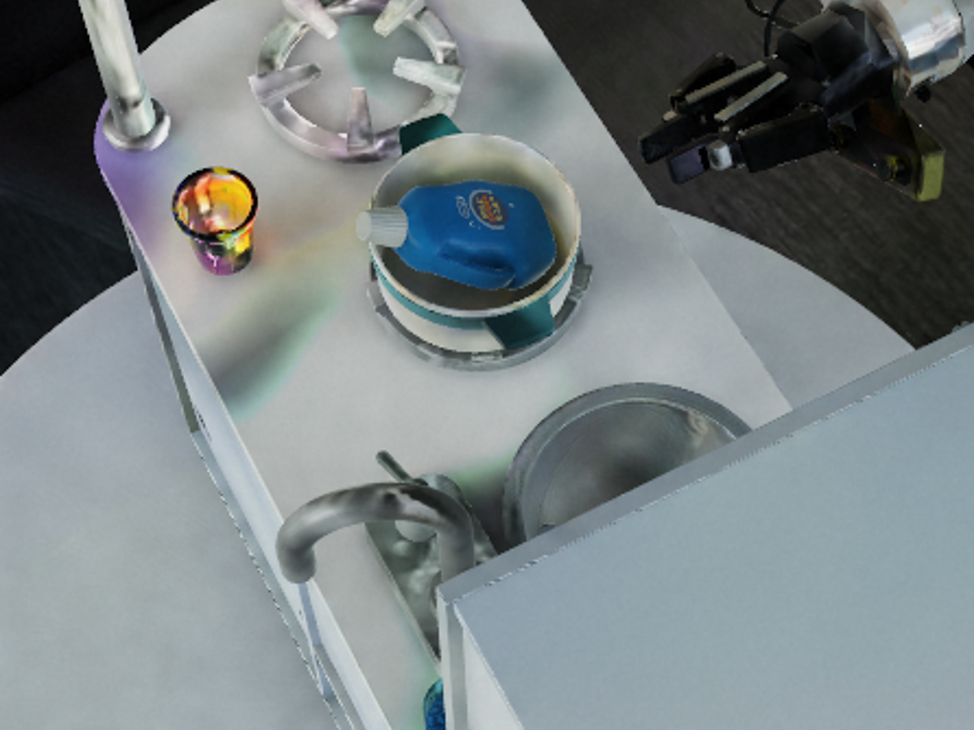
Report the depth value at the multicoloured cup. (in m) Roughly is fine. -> 1.3 m
